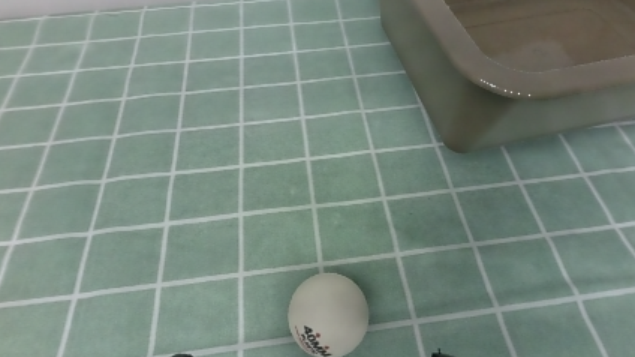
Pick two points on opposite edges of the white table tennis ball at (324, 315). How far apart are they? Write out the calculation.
True span ~ 3.8 cm
Endpoints: (287, 315), (368, 315)
Apparent span = 368 - 287 = 81 px
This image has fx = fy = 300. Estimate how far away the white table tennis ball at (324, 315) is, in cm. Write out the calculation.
Depth = focal length * true span / apparent span = 300 * 3.8 / 81 = 14.1 cm
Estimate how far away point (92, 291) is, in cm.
17.7
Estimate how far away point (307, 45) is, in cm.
27.9
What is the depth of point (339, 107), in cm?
24.3
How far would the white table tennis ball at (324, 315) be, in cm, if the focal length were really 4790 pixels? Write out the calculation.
Depth = focal length * true span / apparent span = 4790 * 3.8 / 81 = 224.7 cm
